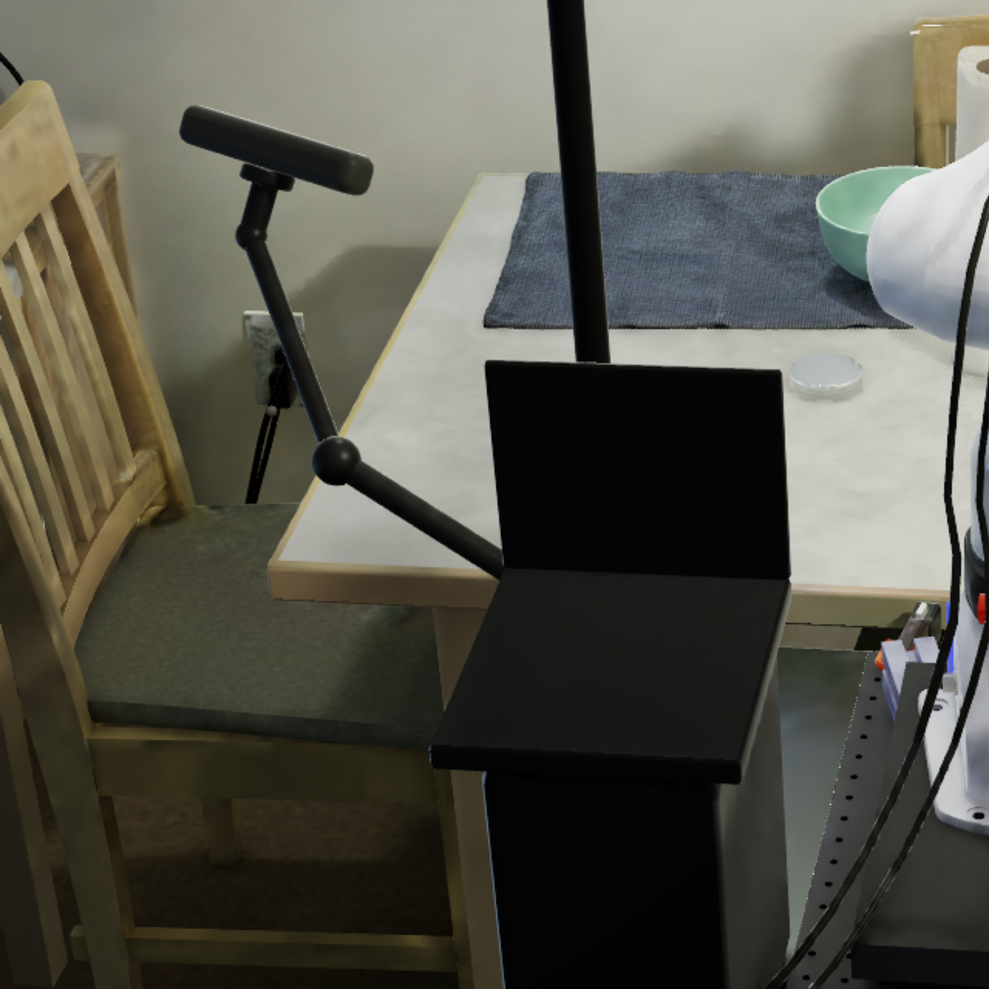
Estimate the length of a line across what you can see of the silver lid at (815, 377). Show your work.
True size ~ 6.1 cm
Edge pixels: (790, 377), (861, 377)
Size in the image = 861 - 790 = 71 px
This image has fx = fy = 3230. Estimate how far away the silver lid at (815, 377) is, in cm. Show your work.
Distance = focal length * true size / size in the image = 3230 * 6.1 / 71 = 277.5 cm
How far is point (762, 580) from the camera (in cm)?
197.2
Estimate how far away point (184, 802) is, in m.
3.586
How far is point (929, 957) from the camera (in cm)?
201.6
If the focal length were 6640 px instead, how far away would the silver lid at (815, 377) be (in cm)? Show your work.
Distance = focal length * true size / size in the image = 6640 * 6.1 / 71 = 570.5 cm
